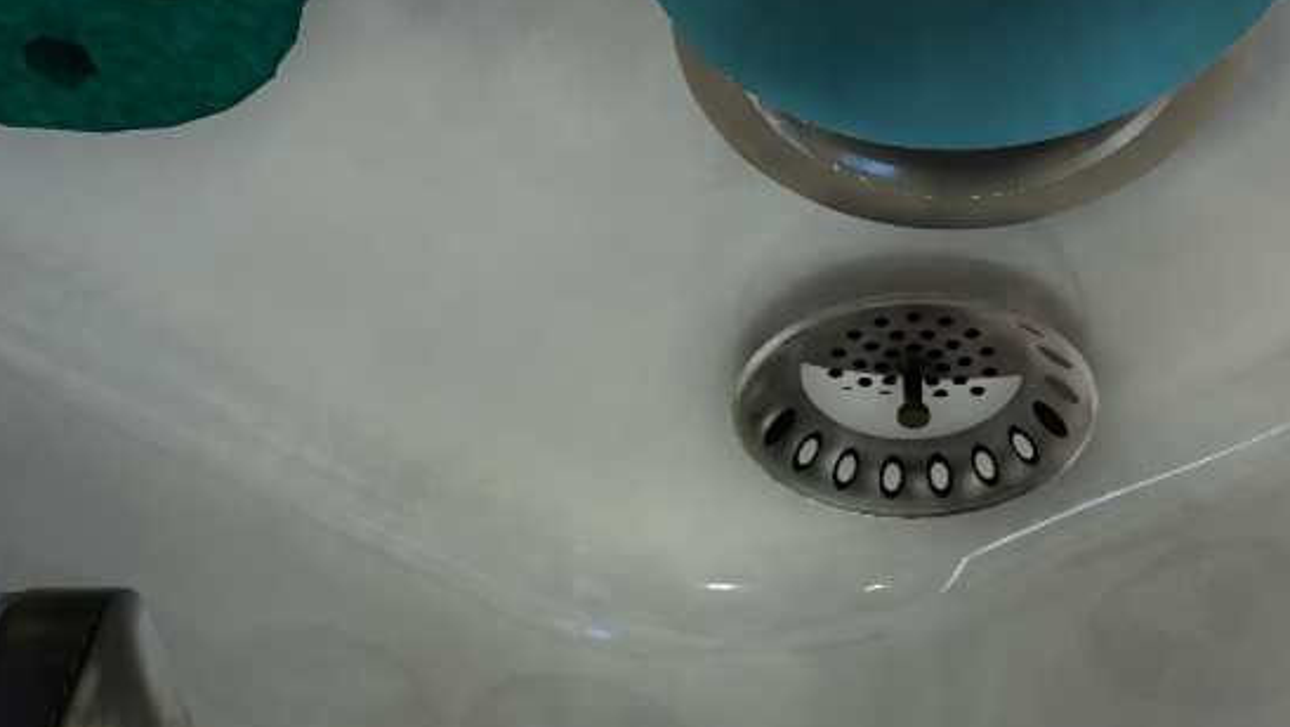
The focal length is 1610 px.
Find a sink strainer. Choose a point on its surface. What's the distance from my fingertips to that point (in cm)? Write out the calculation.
Where the fingertips would meet: at (826, 548), depth ≈ 10.5 cm
Sink strainer: at (972, 485), depth ≈ 41.7 cm
Ahead = object depth - fingertip depth = 41.7 - 10.5 = 31.2 cm
Right of the fingertips ≈ 4.7 cm
Down from the fingertips ≈ 2.3 cm
Distance = sqrt(ahead^2 + right^2 + down^2) = sqrt(31.2^2 + 4.7^2 + 2.3^2) = 31.6 cm
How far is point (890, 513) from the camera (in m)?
0.42
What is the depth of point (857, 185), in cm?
35.2
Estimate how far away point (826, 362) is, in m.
0.40
